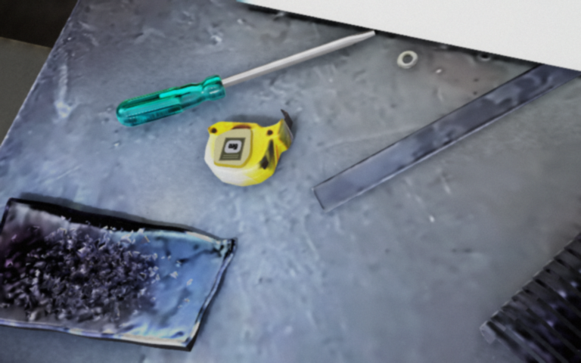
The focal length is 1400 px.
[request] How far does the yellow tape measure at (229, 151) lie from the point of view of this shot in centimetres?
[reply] approximately 110.8 cm
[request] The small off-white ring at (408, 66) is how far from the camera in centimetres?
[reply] approximately 113.3 cm
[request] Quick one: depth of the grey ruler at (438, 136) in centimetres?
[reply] approximately 109.0 cm
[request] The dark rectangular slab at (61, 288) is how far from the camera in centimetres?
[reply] approximately 110.8 cm
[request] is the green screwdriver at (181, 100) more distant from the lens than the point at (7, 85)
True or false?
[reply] false
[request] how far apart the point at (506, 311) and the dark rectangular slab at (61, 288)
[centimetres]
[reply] approximately 35.5 cm
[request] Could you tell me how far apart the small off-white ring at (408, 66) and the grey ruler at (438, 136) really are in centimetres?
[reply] approximately 7.4 cm
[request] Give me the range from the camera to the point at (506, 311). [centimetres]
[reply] approximately 98.7 cm
